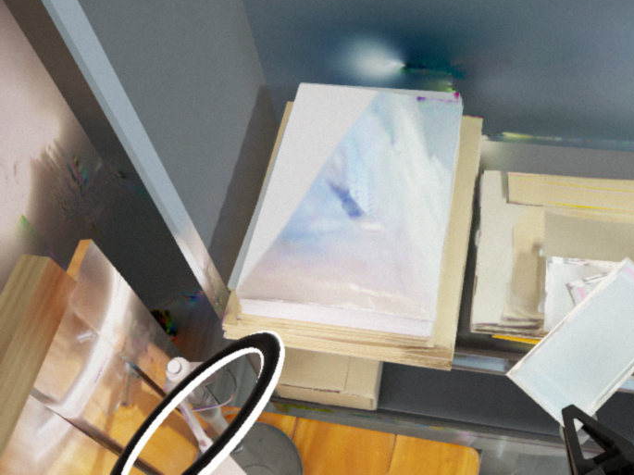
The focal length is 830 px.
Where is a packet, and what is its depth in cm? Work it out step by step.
Pixel: (621, 327)
Edge pixels: (571, 312), (632, 373)
Span in the image = √((632 − 571)² + (373 − 312)²) = 86 px
Real span ≈ 9.2 cm
Depth = focal length × real span ÷ span in the image = 830 × 9.2 ÷ 86 = 88.8 cm
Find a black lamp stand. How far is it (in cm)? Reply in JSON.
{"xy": [269, 443], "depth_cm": 124.5}
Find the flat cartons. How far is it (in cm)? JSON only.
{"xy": [468, 167], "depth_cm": 110.3}
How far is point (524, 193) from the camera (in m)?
1.07
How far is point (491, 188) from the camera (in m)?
1.09
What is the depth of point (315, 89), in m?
1.06
